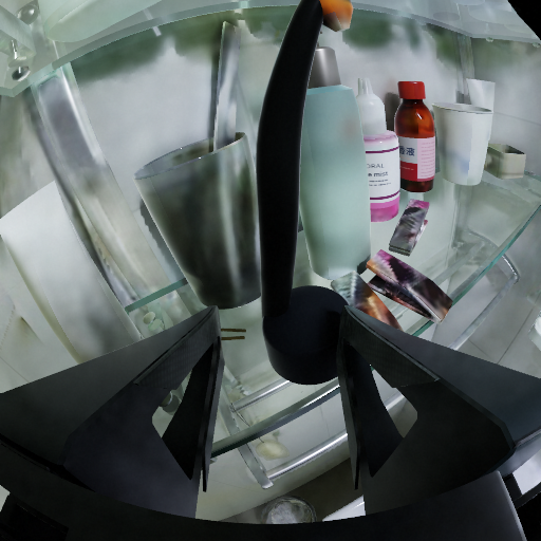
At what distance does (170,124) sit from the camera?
0.491ft

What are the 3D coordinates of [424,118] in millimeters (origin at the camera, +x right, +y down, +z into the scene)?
(131, -129, 176)

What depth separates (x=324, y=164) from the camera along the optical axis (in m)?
0.11

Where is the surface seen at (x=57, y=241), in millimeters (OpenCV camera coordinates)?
(-86, -12, 84)

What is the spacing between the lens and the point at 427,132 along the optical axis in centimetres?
18.2

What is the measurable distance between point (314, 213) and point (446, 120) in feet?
0.63

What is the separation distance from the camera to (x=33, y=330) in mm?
164

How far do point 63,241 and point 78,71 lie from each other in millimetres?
119

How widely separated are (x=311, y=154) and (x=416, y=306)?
0.09 m

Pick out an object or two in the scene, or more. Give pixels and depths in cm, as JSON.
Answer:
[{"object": "small amber bottle", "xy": [412, 154], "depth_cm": 19.9}, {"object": "black curved handle", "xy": [311, 358], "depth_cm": 9.8}, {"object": "white paper cup", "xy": [455, 128], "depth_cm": 18.4}, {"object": "hair clip", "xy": [415, 213], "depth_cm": 16.8}]

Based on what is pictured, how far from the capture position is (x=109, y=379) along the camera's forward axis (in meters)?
0.04

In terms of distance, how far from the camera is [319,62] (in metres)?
0.09

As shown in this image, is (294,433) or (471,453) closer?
(471,453)

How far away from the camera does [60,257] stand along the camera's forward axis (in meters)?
0.09

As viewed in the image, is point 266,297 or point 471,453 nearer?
point 471,453

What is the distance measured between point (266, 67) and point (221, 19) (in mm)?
50

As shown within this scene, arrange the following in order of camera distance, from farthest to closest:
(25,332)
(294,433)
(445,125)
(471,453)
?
1. (294,433)
2. (445,125)
3. (25,332)
4. (471,453)

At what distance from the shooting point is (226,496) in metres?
0.61
